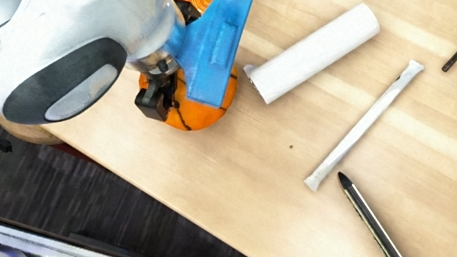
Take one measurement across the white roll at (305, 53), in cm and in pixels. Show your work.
Real span ≈ 20.4 cm
Edge pixels: (254, 86), (371, 11)
Span in pixels = sqrt((371 - 254)^2 + (86 - 11)^2) = 139 px
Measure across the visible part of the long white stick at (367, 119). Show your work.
Real span ≈ 24.6 cm
Edge pixels: (308, 186), (418, 63)
Span in pixels = sqrt((418 - 308)^2 + (186 - 63)^2) = 165 px
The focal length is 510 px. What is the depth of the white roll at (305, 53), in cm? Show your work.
Distance = focal length * real span / span in pixels = 510 * 20.4 / 139 = 74.8 cm
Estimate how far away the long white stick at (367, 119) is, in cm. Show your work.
Distance = focal length * real span / span in pixels = 510 * 24.6 / 165 = 76.0 cm
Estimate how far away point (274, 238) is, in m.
0.725
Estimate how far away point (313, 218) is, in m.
0.729
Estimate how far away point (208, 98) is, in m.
0.537
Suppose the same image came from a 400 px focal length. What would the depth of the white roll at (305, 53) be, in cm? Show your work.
Distance = focal length * real span / span in pixels = 400 * 20.4 / 139 = 58.7 cm
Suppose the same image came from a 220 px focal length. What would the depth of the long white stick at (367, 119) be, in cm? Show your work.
Distance = focal length * real span / span in pixels = 220 * 24.6 / 165 = 32.8 cm
